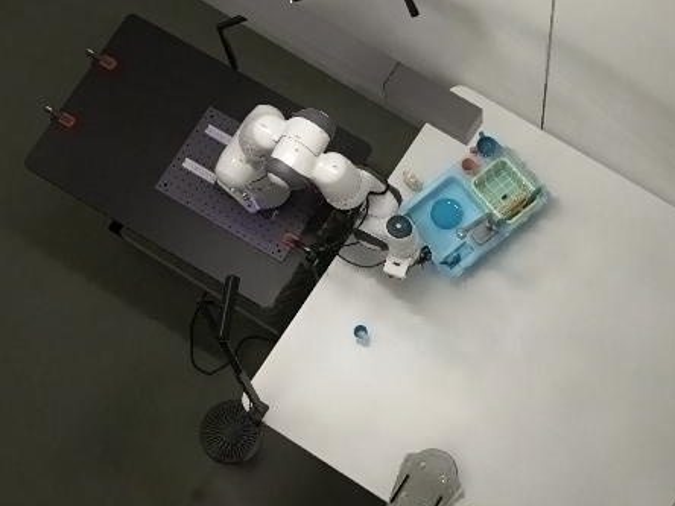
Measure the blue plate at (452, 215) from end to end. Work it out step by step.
True span ≈ 9.9 cm
Edges: (430, 213), (463, 213)
Span in pixels = 463 - 430 = 33 px
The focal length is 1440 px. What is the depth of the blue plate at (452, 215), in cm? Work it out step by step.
Distance = focal length · true span / span in pixels = 1440 · 9.9 / 33 = 432.0 cm
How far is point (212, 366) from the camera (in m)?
4.943
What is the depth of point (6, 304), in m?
5.049
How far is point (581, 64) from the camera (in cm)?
382.6
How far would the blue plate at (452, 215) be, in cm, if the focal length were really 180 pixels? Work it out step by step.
Distance = focal length · true span / span in pixels = 180 · 9.9 / 33 = 54.0 cm
